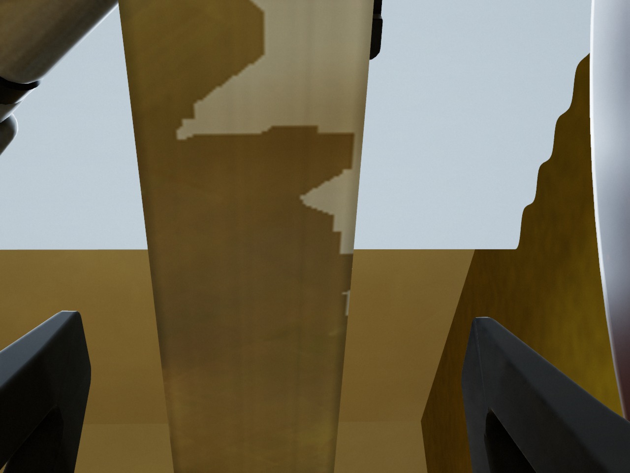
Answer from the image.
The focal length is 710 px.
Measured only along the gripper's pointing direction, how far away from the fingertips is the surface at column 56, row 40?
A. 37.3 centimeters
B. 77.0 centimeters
A
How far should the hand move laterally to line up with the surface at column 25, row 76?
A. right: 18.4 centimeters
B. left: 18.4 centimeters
B
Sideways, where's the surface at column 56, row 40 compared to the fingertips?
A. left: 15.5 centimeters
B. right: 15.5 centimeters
A
